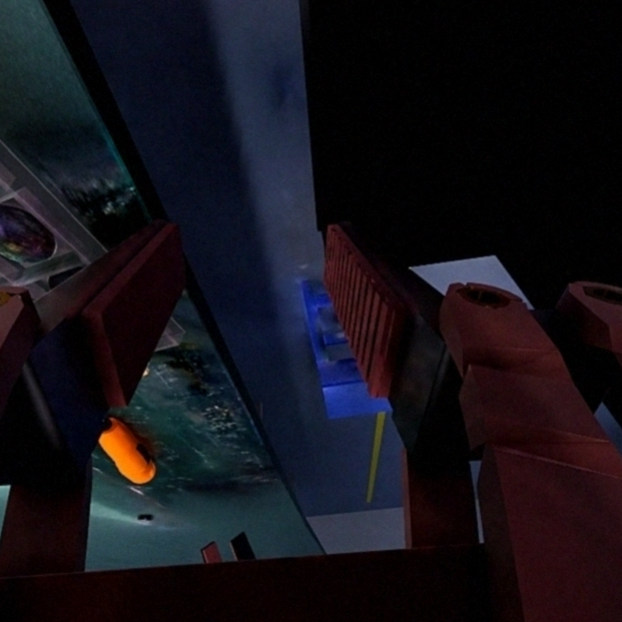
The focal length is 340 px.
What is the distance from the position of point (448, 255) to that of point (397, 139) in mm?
316

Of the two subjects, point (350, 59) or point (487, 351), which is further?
point (350, 59)

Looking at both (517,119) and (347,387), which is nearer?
(517,119)

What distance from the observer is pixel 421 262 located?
80.1 centimetres

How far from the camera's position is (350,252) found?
0.080 m

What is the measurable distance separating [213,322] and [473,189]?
1.404ft

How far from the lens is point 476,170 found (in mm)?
505

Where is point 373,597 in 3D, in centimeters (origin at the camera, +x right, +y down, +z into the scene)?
(0.4, 1.7, 1.9)

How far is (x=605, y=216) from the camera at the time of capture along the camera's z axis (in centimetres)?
32.1

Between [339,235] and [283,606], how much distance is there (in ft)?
0.271

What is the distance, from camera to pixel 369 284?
0.064m

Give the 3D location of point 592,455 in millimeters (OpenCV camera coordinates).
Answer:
(19, 10, 24)

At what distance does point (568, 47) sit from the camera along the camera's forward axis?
1.695 feet

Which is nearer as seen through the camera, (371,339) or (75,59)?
(371,339)

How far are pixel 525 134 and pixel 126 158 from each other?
0.456 metres

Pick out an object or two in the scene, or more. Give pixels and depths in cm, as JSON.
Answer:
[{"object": "orange screwdriver", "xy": [126, 456], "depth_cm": 46.0}]

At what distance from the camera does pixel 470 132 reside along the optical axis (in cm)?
50.7

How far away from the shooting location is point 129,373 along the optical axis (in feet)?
0.192
